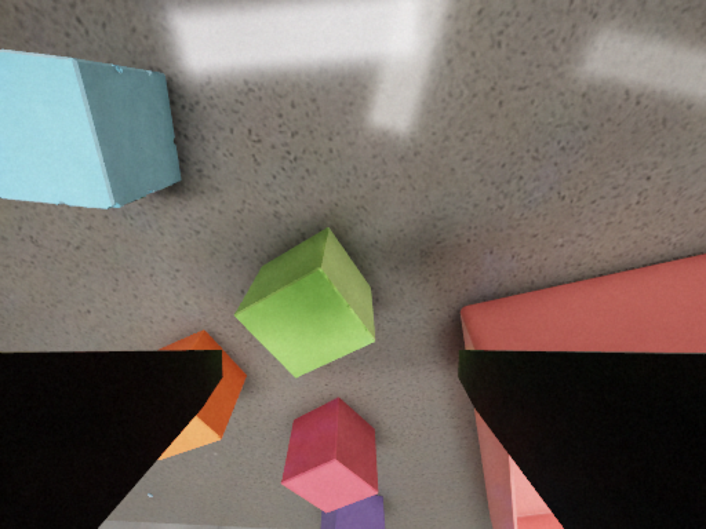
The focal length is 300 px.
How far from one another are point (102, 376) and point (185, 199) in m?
0.15

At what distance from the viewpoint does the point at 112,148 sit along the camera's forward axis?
0.13 m

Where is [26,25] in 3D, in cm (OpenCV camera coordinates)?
(-16.0, -11.7, 14.9)

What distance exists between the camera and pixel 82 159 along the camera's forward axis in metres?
0.12

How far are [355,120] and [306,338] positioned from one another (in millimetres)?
123

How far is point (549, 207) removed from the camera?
0.19 meters

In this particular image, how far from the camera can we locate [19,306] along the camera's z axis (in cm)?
22.8

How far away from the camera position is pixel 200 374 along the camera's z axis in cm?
9.2

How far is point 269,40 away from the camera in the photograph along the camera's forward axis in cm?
15.1

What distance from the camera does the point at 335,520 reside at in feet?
1.03

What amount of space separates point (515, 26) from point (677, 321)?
172 mm

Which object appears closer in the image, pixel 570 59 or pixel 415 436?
pixel 570 59

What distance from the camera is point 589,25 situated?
0.15 meters

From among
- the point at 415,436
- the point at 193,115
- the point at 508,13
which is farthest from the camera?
the point at 415,436

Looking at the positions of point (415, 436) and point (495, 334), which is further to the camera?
point (415, 436)

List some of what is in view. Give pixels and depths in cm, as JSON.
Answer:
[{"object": "green block", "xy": [291, 321], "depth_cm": 16.2}, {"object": "red block", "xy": [316, 459], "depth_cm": 23.4}, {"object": "blue block", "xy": [99, 134], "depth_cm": 12.0}]

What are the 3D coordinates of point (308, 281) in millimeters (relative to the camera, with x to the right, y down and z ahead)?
(-22, 9, 150)

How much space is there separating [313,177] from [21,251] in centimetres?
20.8
